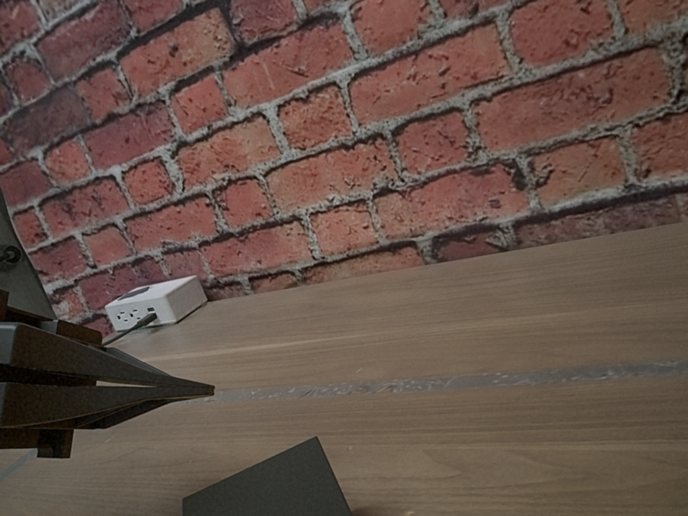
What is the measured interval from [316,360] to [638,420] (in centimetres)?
31.6

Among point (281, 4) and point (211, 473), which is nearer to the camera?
point (211, 473)

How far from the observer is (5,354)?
31.3 cm

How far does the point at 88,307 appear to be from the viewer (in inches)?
42.84

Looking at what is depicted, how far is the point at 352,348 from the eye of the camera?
613 mm

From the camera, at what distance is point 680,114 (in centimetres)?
58.9

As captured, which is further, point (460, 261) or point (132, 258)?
point (132, 258)

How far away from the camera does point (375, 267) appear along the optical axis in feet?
2.66

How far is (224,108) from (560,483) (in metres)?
0.63

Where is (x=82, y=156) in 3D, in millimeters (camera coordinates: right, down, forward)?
(-396, -153, 972)

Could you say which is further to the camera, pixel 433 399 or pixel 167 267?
pixel 167 267

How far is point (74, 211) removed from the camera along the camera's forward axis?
1033mm

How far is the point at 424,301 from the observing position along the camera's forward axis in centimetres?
66.1

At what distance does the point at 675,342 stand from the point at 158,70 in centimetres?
68.9

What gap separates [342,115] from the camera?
74.5 centimetres

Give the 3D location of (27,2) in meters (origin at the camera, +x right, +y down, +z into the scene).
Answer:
(-0.440, -0.356, 0.893)

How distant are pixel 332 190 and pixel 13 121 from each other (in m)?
0.56
